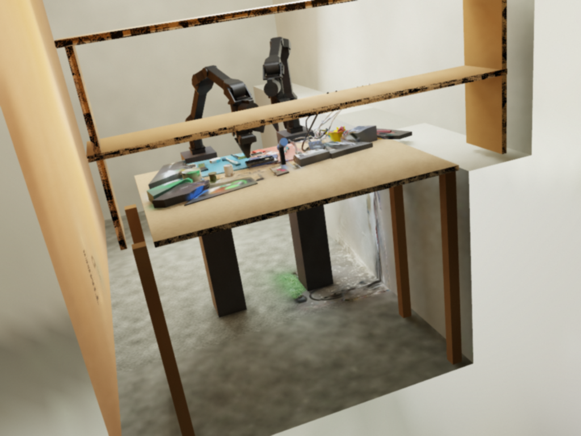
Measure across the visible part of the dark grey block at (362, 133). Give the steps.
Real size ≈ 13.8 cm
Edges: (342, 133), (376, 133)
Size in pixels = 376 − 342 = 34 px
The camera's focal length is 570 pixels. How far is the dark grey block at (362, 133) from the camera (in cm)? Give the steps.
Distance from the camera = focal length × real size / size in pixels = 570 × 13.8 / 34 = 231.4 cm
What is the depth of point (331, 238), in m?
3.401
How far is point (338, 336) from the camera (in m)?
2.449
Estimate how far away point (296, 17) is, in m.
3.792
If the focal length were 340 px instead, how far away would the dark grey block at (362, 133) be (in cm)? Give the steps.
Distance from the camera = focal length × real size / size in pixels = 340 × 13.8 / 34 = 138.0 cm
